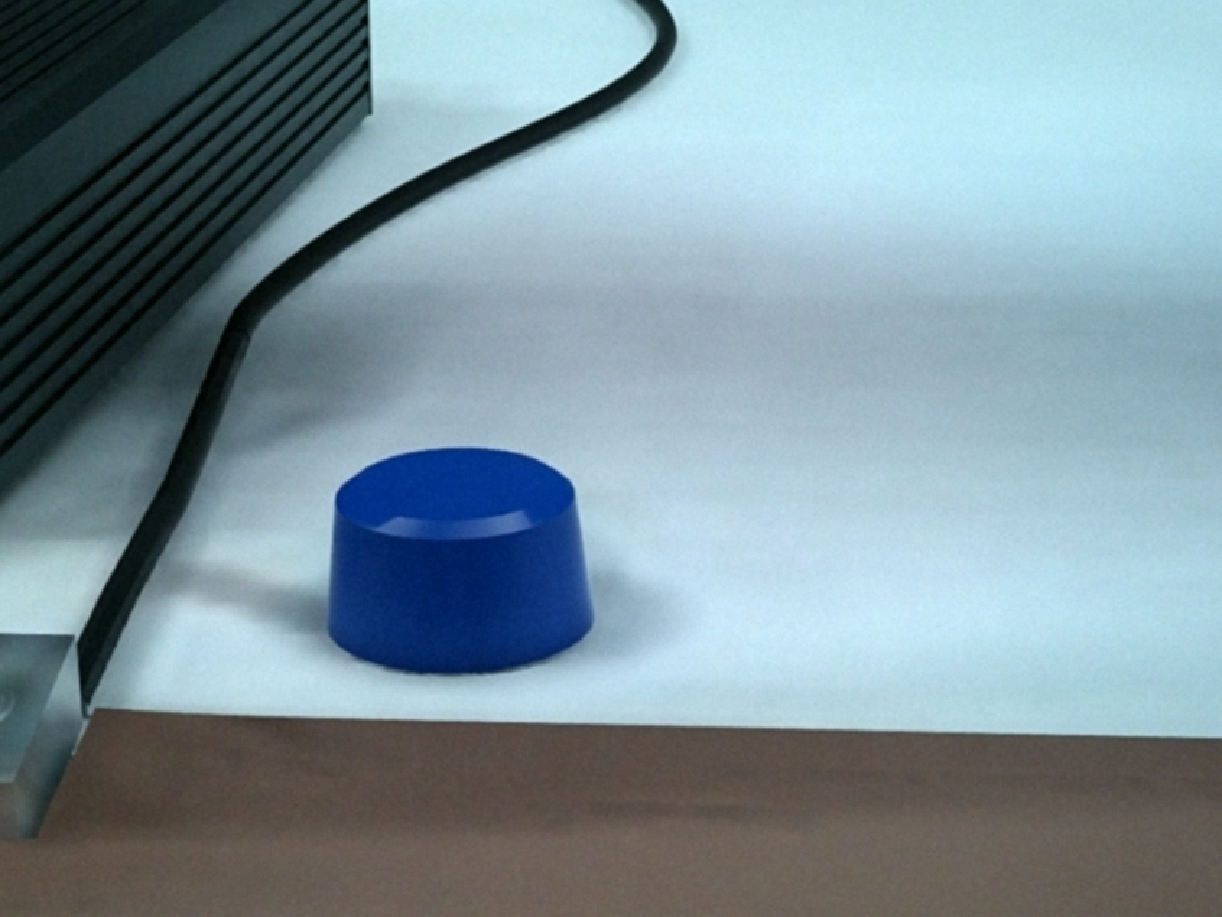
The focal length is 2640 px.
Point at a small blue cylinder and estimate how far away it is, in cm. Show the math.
Location: (500, 600)
Edge pixels: (330, 560), (586, 560)
Size in pixels = 586 - 330 = 256 px
Actual size ~ 3.9 cm
Distance = focal length * actual size / size in pixels = 2640 * 3.9 / 256 = 40.2 cm
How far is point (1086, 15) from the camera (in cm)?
75.3
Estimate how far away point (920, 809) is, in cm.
34.2
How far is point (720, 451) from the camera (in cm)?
47.5
